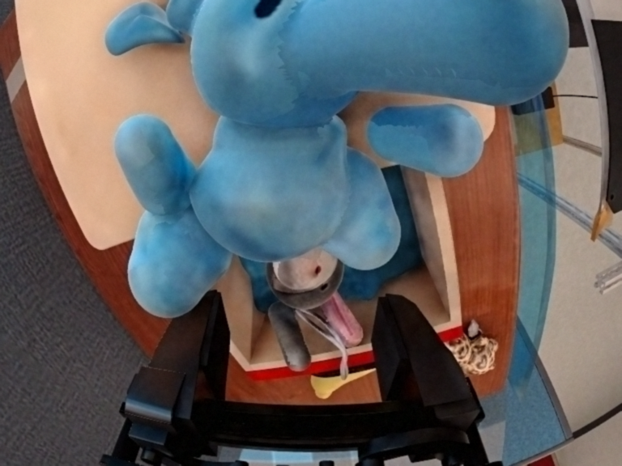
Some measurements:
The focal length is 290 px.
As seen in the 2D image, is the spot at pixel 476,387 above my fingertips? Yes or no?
no
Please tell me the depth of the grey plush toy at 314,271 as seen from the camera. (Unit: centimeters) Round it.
roughly 10cm
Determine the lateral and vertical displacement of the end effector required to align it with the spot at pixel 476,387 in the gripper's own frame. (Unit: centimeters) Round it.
right by 20cm, then down by 21cm
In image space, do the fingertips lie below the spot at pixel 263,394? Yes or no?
no
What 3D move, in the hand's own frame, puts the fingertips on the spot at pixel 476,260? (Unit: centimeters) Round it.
right by 13cm, then down by 4cm, then forward by 9cm
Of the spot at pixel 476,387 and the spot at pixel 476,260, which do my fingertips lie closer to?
the spot at pixel 476,260
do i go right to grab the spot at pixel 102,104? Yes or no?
no
